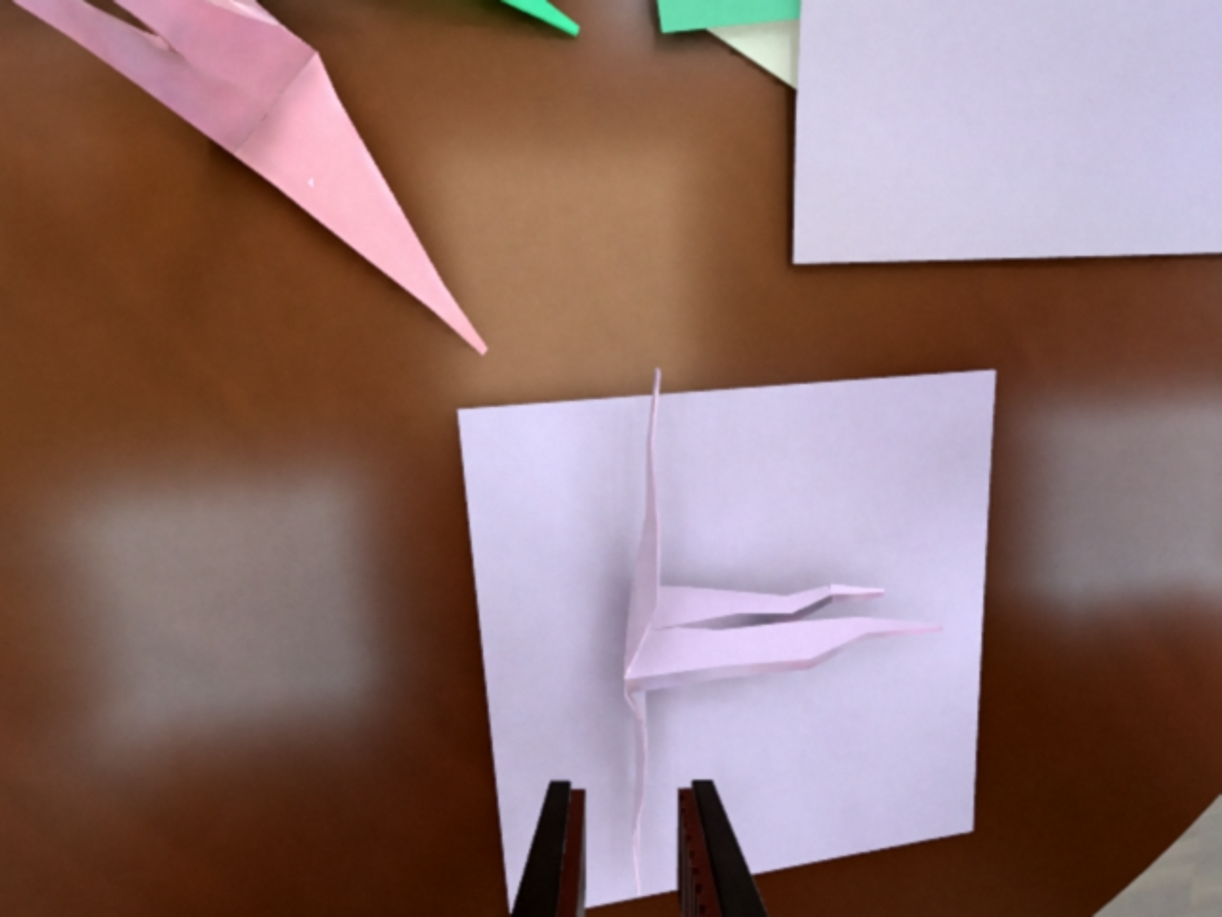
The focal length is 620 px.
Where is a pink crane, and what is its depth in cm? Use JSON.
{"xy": [205, 44], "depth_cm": 9.9}
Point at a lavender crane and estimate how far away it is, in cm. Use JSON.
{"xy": [674, 616], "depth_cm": 15.2}
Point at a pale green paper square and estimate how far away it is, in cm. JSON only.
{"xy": [770, 46], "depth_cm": 14.8}
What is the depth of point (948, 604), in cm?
18.1
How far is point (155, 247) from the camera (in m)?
0.135
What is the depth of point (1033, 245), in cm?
16.6
